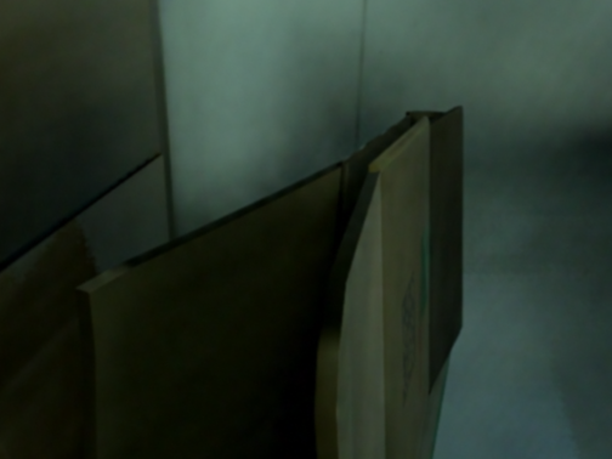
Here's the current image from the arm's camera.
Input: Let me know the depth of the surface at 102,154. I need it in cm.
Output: Roughly 50.8 cm
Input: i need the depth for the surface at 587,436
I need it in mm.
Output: Roughly 720 mm
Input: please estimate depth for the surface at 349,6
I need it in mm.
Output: Roughly 584 mm
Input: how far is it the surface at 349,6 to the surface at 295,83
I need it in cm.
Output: Roughly 8.7 cm
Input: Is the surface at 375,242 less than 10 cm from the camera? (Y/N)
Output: N
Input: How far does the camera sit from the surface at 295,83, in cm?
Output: Roughly 62.2 cm
